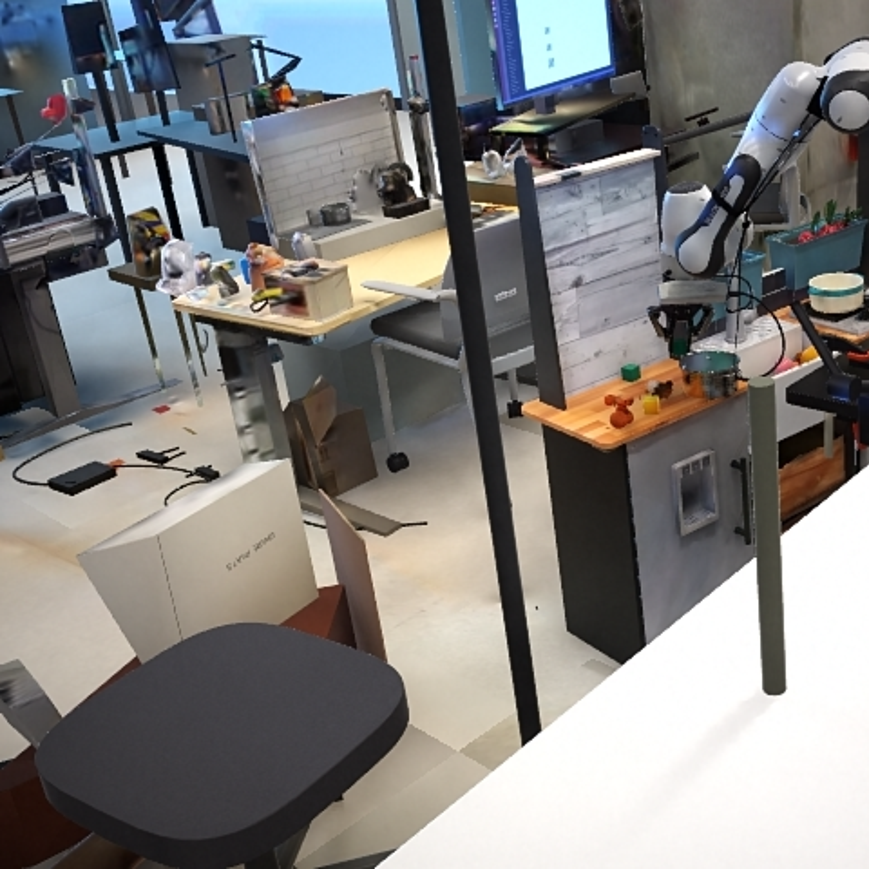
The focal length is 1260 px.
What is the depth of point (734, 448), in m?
2.676
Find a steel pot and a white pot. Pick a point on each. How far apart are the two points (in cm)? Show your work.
Steel pot: pixel (697, 366), depth: about 267.7 cm
White pot: pixel (837, 301), depth: about 286.9 cm
Gap across the image: about 37.1 cm
Depth gap = 286.9 - 267.7 = 19.2 cm
Total distance = sqrt(gap across the image^2 + depth gap^2) = sqrt(37.1^2 + 19.2^2) = 41.8 cm
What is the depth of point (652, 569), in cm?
262.9
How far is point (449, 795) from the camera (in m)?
2.421
